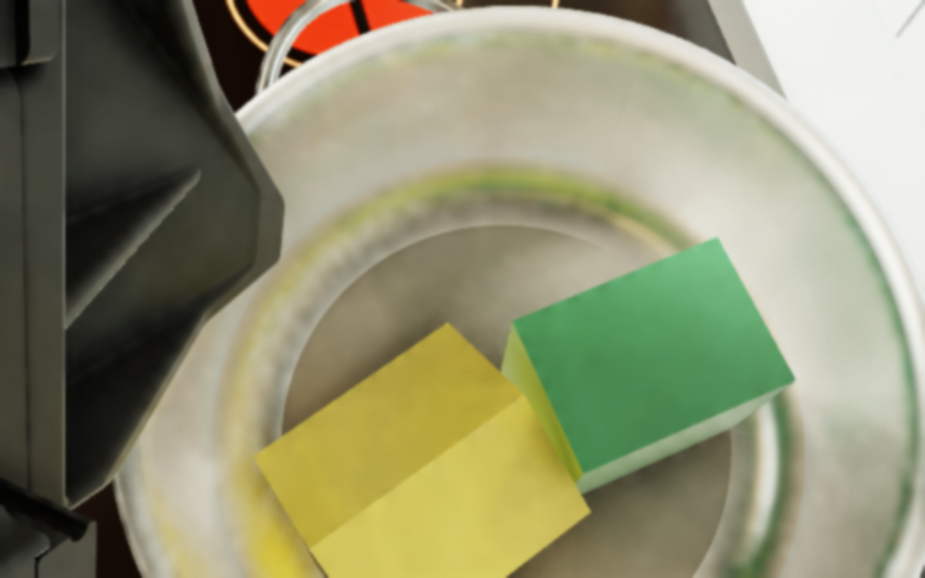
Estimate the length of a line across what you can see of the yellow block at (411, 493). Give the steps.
Actual span ≈ 4.0 cm
Edge pixels: (316, 559), (533, 410)
Span in the image = √((533 - 316)² + (559 - 410)²) = 263 px
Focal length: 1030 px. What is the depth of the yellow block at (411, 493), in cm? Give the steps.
Depth = focal length × actual span / span in the image = 1030 × 4.0 / 263 = 15.7 cm
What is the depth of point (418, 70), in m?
0.17
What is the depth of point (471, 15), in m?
0.17
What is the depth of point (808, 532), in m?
0.18
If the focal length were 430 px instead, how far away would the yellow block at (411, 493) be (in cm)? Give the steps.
Depth = focal length × actual span / span in the image = 430 × 4.0 / 263 = 6.5 cm
